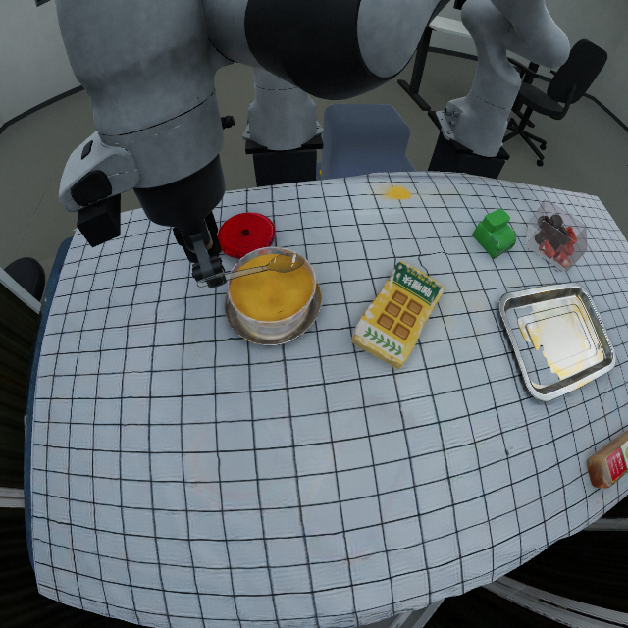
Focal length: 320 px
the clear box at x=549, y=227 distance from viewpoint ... 470 mm.
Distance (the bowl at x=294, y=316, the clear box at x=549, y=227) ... 490 mm.
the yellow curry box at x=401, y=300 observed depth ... 448 mm.
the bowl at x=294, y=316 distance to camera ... 394 mm.
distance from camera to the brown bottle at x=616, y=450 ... 315 mm.
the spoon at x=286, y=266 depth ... 398 mm.
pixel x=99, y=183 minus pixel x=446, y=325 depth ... -283 mm.
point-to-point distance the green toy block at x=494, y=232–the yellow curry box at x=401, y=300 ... 238 mm.
